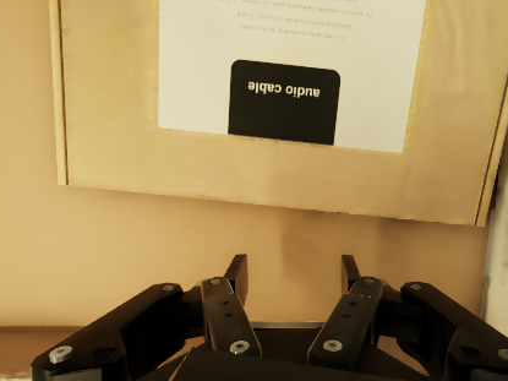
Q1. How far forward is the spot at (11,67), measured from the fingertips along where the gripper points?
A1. 23 mm

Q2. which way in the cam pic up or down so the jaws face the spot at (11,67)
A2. Up

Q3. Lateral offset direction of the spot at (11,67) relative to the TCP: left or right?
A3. Left

